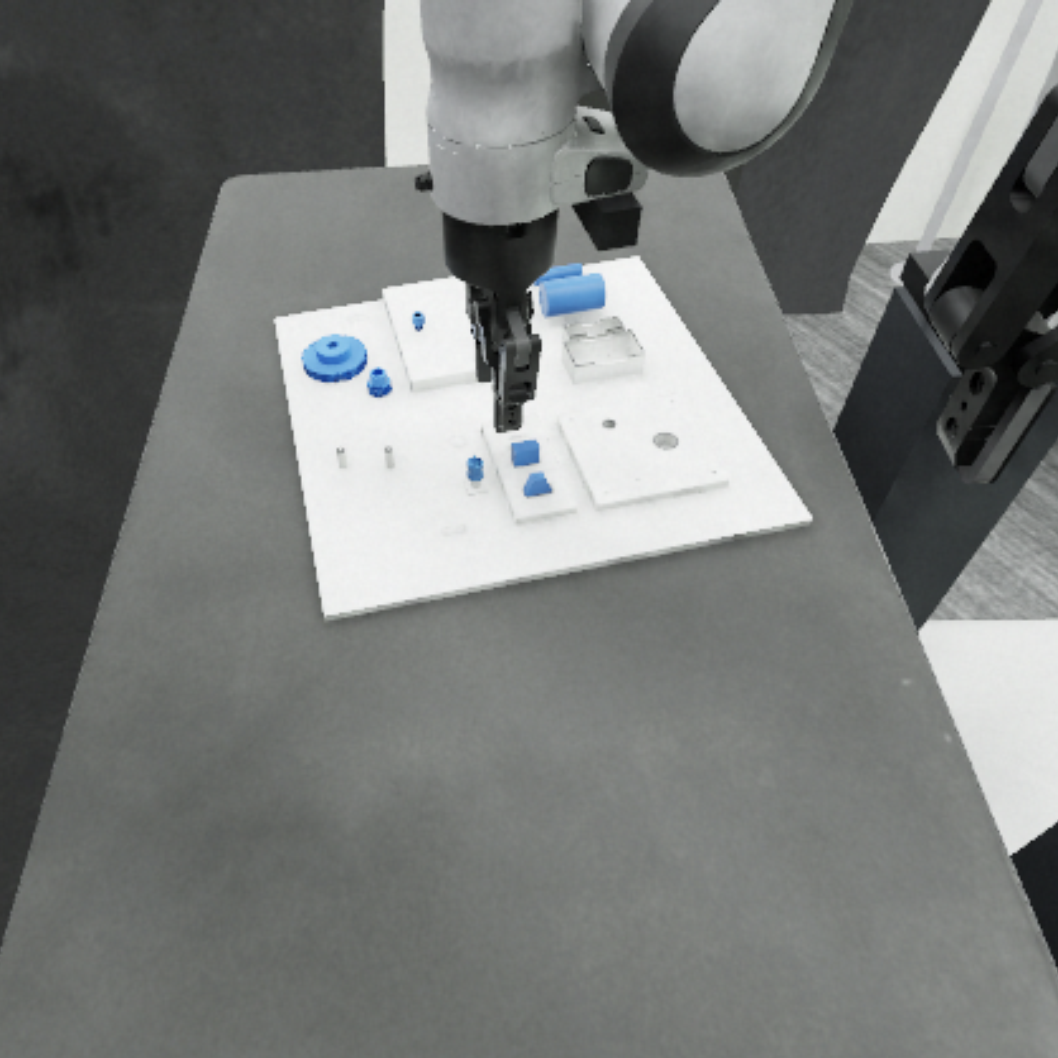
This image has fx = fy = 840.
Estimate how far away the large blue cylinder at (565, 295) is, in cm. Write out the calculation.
Actual size ≈ 6.3 cm
Edge pixels: (539, 300), (604, 289)
Size in the image = √((604 − 539)² + (300 − 289)²) = 66 px
Distance = focal length × actual size ÷ size in the image = 840 × 6.3 ÷ 66 = 80.2 cm
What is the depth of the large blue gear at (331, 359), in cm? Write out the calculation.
Actual size ≈ 6.2 cm
Edge pixels: (301, 359), (366, 359)
Size in the image = 366 − 301 = 65 px
Distance = focal length × actual size ÷ size in the image = 840 × 6.2 ÷ 65 = 80.1 cm
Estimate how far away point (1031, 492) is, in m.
1.649
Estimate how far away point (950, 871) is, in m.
0.494
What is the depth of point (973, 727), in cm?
111.3
